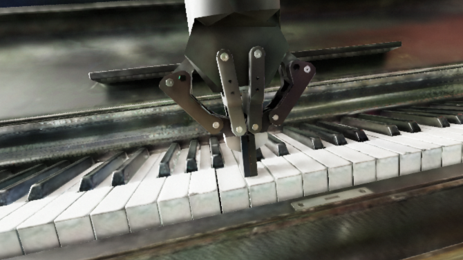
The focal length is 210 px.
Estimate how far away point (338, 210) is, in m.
0.164
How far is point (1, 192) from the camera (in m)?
0.191
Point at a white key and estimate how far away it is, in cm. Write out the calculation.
Position in the image: (200, 179)
Opposite edges: (190, 183), (216, 180)
Size in pixels = sqrt((216 - 190)**2 + (183 - 180)**2) = 26 px
Real size ~ 2.3 cm
Depth = focal length * real size / size in pixels = 210 * 2.3 / 26 = 18.6 cm
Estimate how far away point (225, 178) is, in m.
0.191
